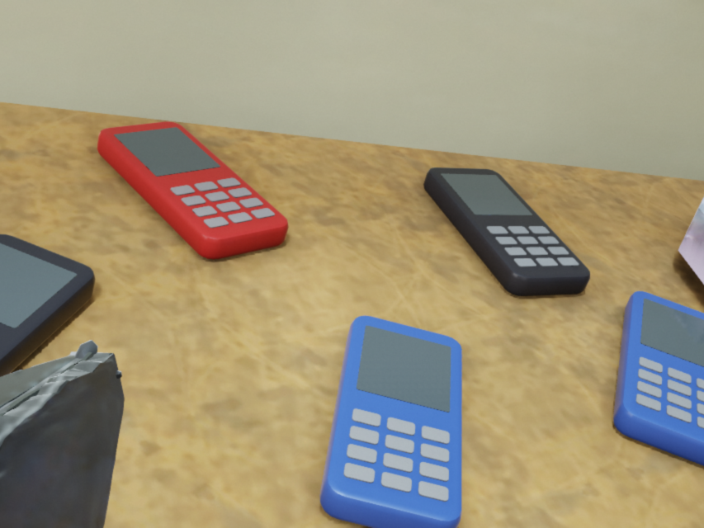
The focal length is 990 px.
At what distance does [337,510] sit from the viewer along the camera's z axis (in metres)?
0.343

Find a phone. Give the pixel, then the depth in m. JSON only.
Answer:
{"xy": [387, 431], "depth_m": 0.371}

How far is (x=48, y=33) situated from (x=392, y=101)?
0.215m

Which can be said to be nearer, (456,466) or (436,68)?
(456,466)

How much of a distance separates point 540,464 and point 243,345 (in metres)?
0.131

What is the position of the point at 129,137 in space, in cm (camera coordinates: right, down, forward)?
(-11.5, -6.5, 51.4)

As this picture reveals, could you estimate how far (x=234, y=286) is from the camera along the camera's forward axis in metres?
0.450

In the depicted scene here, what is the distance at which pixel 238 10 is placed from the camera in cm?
58.2

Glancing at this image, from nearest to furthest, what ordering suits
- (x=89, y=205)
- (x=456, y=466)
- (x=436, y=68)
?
(x=456, y=466)
(x=89, y=205)
(x=436, y=68)

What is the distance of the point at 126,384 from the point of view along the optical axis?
380 mm

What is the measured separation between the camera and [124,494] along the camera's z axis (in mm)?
334

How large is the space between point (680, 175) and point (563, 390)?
360mm

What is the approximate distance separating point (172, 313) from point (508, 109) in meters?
0.333

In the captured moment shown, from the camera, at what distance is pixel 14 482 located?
0.077 m

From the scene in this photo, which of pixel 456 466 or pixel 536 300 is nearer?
pixel 456 466

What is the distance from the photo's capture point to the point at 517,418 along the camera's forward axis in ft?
1.374

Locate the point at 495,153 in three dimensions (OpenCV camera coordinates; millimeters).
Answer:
(100, -76, 689)

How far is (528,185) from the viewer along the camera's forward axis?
0.616 m
